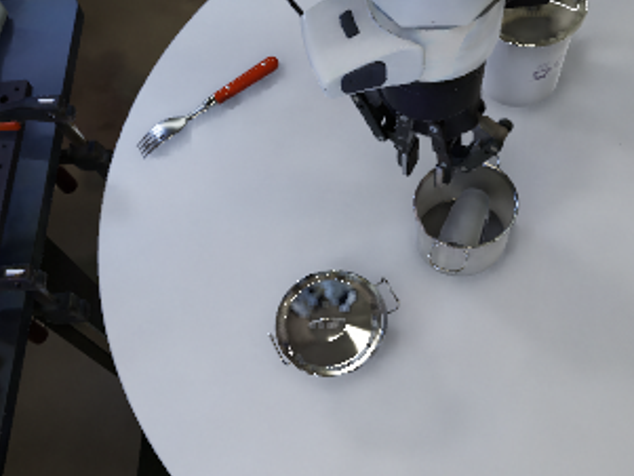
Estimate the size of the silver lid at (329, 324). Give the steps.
True size ≈ 10.1 cm
Edge pixels: (329, 269), (329, 377)
Size in pixels = 377 - 269 = 108 px
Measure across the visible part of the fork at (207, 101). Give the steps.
True size ≈ 18.9 cm
Edge pixels: (139, 148), (275, 57)
Size in pixels = √((275 - 139)² + (148 - 57)²) = 164 px
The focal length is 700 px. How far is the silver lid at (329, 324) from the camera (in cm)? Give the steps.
Distance from the camera = focal length × true size / size in pixels = 700 × 10.1 / 108 = 65.5 cm
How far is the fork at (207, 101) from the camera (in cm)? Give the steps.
Distance from the camera = focal length × true size / size in pixels = 700 × 18.9 / 164 = 80.7 cm
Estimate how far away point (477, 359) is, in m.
0.66
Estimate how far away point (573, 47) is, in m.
0.76
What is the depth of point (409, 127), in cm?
56.4
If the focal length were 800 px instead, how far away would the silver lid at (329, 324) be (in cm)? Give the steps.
Distance from the camera = focal length × true size / size in pixels = 800 × 10.1 / 108 = 74.8 cm
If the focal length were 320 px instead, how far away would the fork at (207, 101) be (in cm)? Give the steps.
Distance from the camera = focal length × true size / size in pixels = 320 × 18.9 / 164 = 36.9 cm
